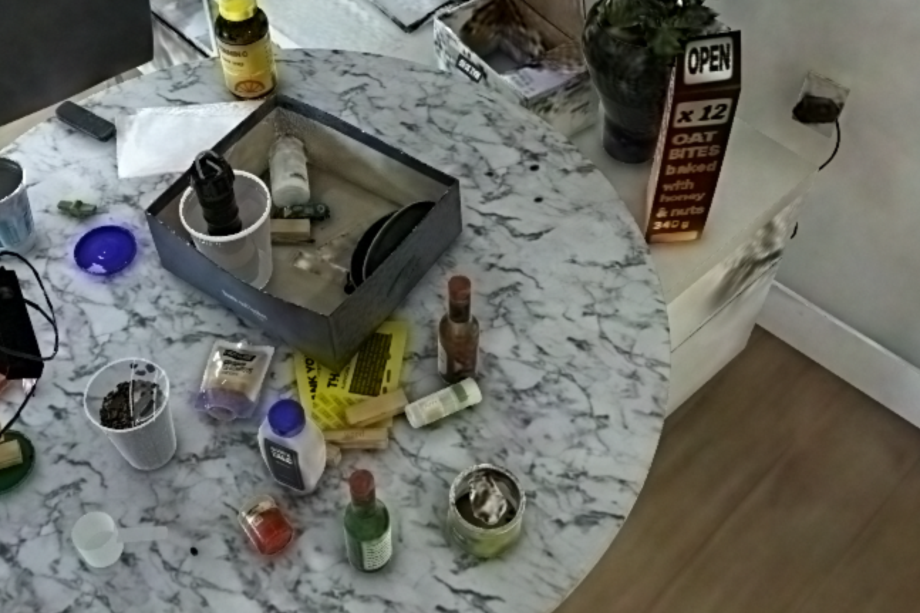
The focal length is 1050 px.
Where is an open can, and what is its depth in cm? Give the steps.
Position in the image: (494, 488)
Opposite edges: (477, 555), (493, 463)
Size in the image = √((493 − 477)² + (555 − 463)²) = 93 px
Physical size ≈ 10.0 cm
Distance from the camera = focal length × physical size ÷ size in the image = 1050 × 10.0 ÷ 93 = 112.9 cm
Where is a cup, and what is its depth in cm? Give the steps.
Position in the image: (158, 447)
Opposite edges: (91, 419), (170, 410)
Size in the image = √((170 − 91)² + (419 − 410)²) = 80 px
Physical size ≈ 9.0 cm
Distance from the camera = focal length × physical size ÷ size in the image = 1050 × 9.0 ÷ 80 = 118.1 cm
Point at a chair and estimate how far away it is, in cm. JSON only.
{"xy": [33, 19], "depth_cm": 189.7}
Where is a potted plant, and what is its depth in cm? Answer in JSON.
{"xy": [629, 49], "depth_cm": 147.7}
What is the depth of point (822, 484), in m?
1.96
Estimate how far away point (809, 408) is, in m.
2.06
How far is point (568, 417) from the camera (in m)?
1.25
